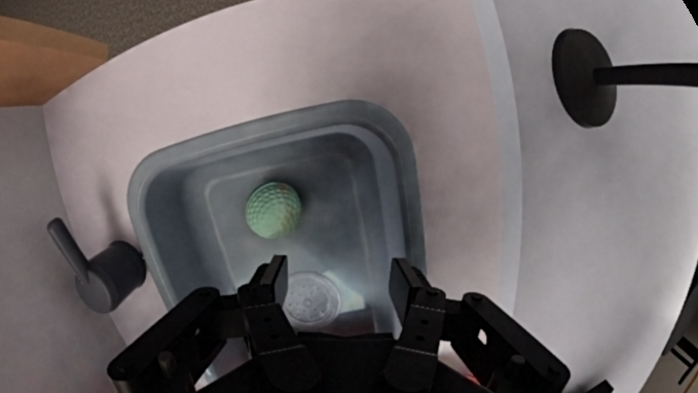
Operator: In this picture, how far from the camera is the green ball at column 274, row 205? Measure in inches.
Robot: approximately 7.4 inches
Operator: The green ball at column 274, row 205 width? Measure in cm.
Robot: approximately 3.8 centimeters
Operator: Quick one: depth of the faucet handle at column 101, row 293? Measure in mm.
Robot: approximately 137 millimeters
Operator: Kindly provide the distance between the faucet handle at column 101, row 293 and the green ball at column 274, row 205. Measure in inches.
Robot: approximately 4.9 inches
